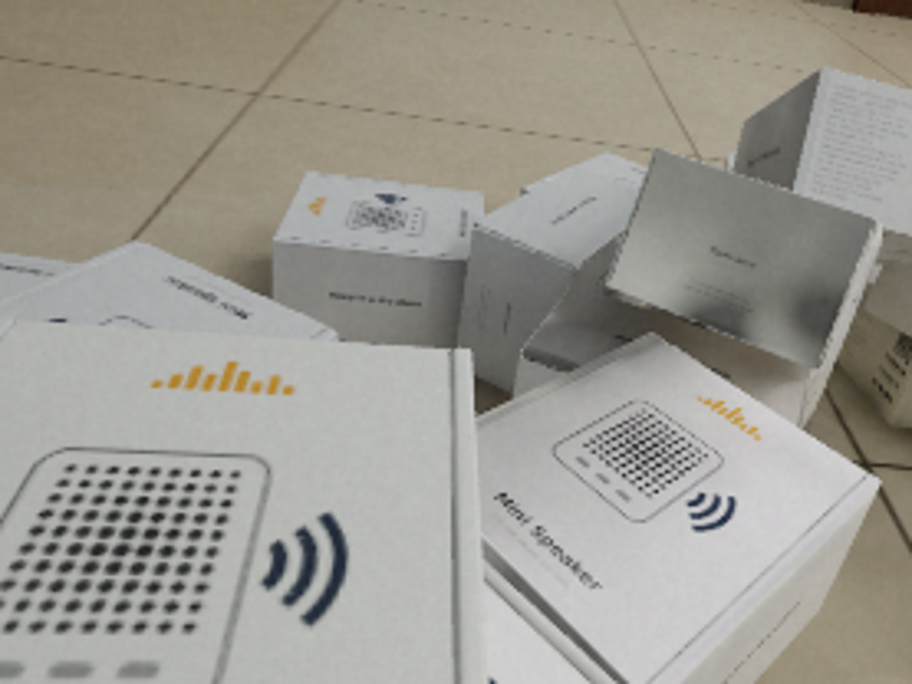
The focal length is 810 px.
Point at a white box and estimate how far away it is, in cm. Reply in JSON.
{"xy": [650, 577], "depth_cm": 28.2}
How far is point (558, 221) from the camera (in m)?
0.613
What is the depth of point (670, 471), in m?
0.330
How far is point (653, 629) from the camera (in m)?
0.264
